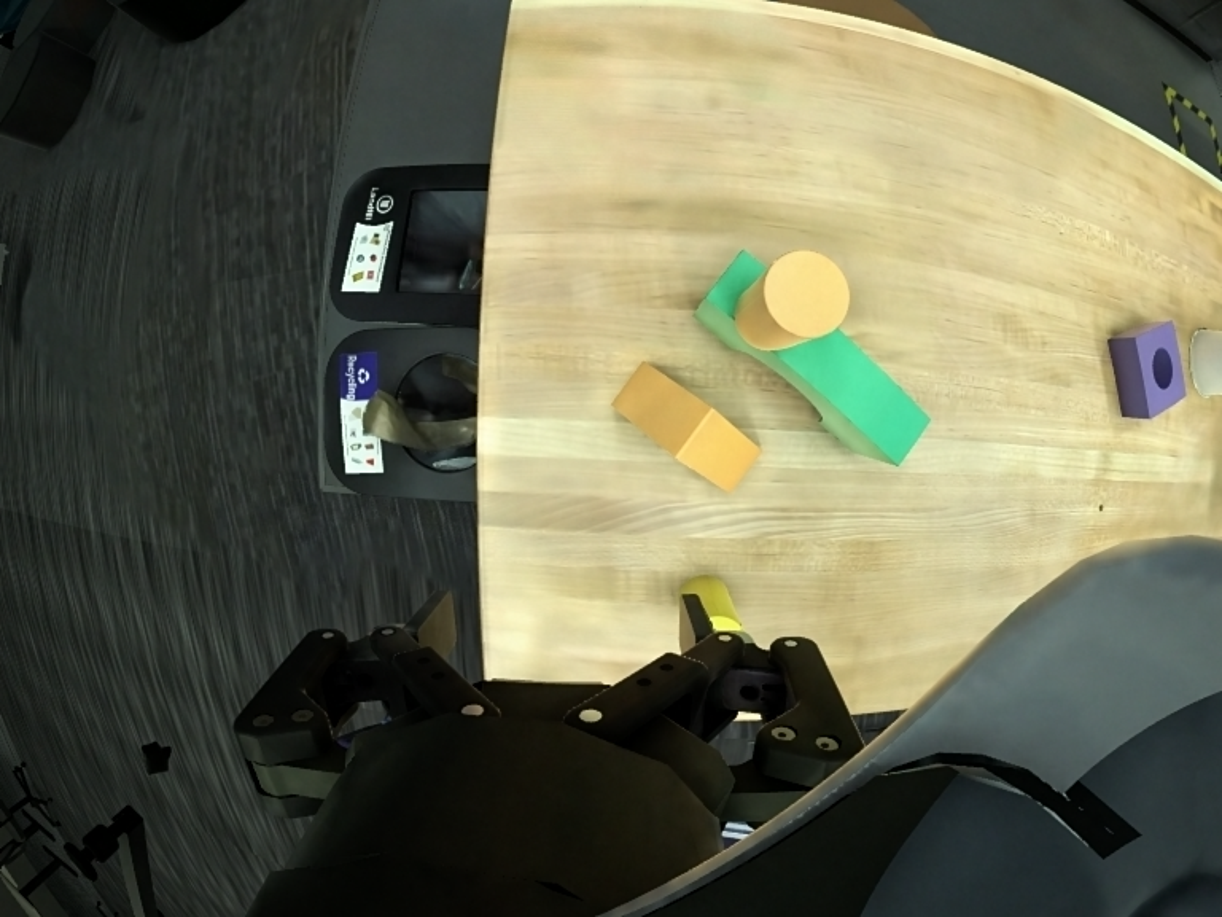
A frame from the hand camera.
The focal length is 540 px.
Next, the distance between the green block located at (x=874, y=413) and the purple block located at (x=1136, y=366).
312mm.
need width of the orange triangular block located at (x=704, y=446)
37mm.
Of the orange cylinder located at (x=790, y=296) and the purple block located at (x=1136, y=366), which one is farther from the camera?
The purple block.
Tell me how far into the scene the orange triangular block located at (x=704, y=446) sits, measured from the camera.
325mm.
